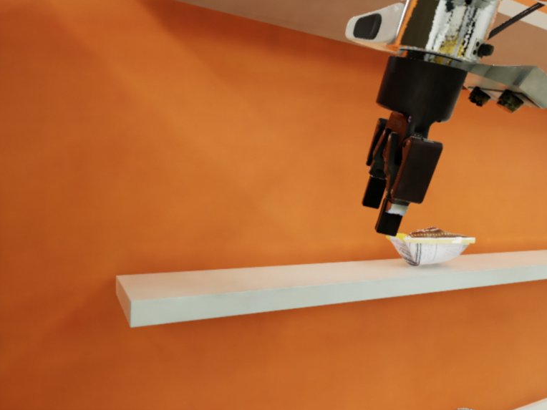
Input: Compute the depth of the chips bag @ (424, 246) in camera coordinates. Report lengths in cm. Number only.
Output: 62.5
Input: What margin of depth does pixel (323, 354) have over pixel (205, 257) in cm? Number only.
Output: 10.1
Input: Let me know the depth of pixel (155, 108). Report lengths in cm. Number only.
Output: 56.5
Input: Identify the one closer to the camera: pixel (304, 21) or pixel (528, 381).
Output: pixel (304, 21)
